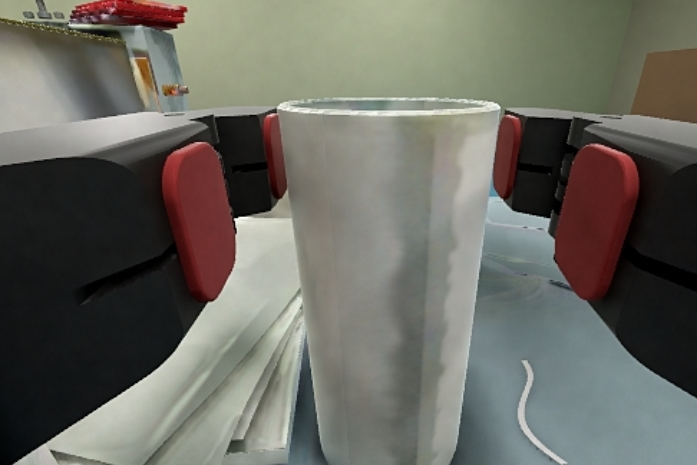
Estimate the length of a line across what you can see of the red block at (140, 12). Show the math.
Real span ~ 12.6 cm
Opposite edges: (76, 8), (184, 16)
Span in pixels = sqrt((184 - 76)**2 + (16 - 8)**2) = 108 px
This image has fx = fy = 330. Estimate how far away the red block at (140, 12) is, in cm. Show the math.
Distance = focal length * real span / span in pixels = 330 * 12.6 / 108 = 38.5 cm
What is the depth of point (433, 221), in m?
0.10
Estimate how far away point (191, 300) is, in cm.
6.9
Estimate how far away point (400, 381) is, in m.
0.13
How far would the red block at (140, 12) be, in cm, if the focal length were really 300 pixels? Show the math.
Distance = focal length * real span / span in pixels = 300 * 12.6 / 108 = 35.0 cm
